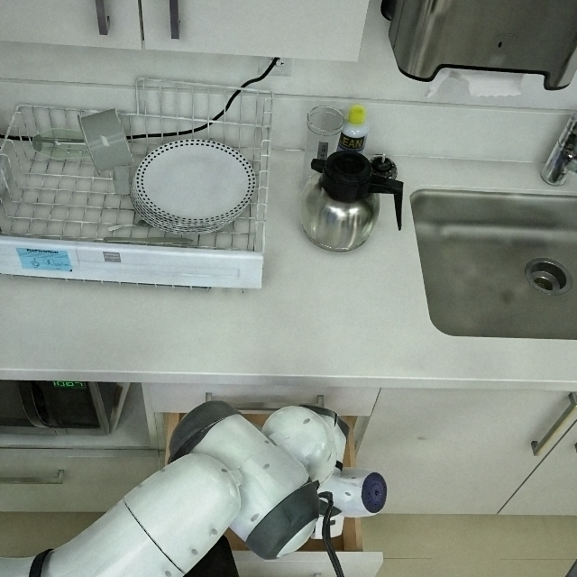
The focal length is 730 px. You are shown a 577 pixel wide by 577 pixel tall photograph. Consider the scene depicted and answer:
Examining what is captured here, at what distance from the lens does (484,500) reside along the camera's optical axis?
1.949 m

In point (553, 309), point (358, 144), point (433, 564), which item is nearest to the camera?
point (358, 144)

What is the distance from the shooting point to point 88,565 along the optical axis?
762 mm

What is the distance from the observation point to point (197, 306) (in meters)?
1.437

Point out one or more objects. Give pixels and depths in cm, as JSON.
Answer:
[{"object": "silver coffee carafe", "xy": [332, 216], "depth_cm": 146.8}, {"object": "grey container", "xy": [123, 187], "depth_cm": 157.1}, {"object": "plate", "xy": [205, 182], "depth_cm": 159.2}, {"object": "white wire dish rack", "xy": [103, 257], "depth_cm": 135.2}]

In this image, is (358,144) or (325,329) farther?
(358,144)

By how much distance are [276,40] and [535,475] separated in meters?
1.261

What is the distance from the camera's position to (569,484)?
1869 millimetres

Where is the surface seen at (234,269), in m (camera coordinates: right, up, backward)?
(-0.101, 0.037, -1.376)

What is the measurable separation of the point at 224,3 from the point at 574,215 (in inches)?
42.36

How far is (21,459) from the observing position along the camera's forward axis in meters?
1.673

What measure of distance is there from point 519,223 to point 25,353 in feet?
3.865

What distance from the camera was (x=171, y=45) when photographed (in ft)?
3.769

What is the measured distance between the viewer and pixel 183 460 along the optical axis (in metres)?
0.829

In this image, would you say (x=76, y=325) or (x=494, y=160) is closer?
(x=76, y=325)

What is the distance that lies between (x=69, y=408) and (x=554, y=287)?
3.853 ft

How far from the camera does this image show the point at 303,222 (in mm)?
1538

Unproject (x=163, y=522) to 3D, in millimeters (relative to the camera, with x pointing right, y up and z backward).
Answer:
(-133, -249, -778)
